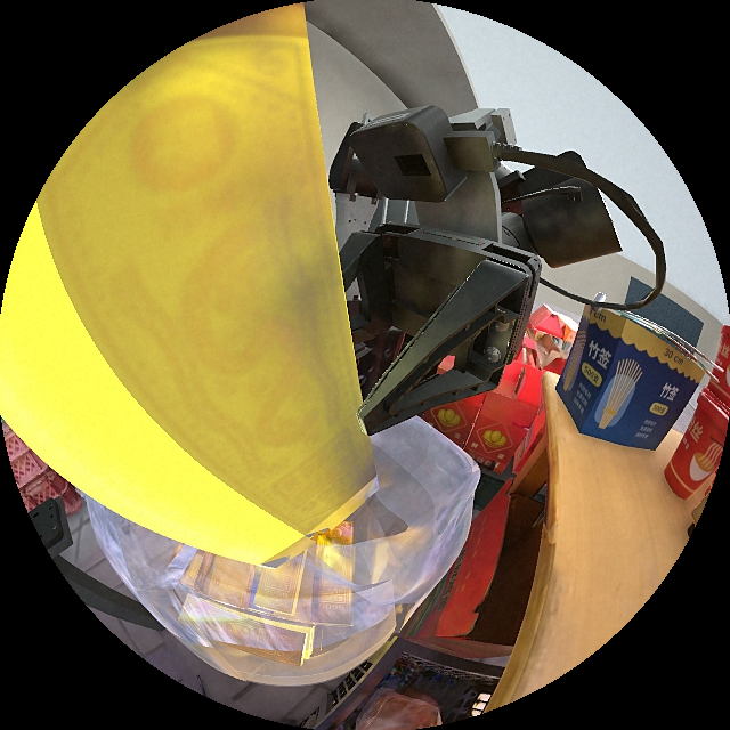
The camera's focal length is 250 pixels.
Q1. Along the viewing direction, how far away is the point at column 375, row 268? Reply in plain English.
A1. The distance between the lens and the point at column 375, row 268 is 137mm.

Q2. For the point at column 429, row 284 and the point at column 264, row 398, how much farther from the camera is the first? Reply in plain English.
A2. With the point at column 264, row 398 set to zero depth, the point at column 429, row 284 sits at 68mm.

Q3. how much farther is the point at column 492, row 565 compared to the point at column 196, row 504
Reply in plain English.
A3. Behind the point at column 196, row 504, at a greater camera distance, sits the point at column 492, row 565, by 178mm.

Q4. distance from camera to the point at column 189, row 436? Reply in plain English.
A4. From where the picture was taken, the point at column 189, row 436 is about 52mm away.

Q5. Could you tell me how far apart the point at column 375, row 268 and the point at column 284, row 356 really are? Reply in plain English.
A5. Between the point at column 375, row 268 and the point at column 284, row 356, the distance is 94mm.

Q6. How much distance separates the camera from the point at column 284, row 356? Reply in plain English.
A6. Relative to the camera, the point at column 284, row 356 sits at a depth of 64mm.

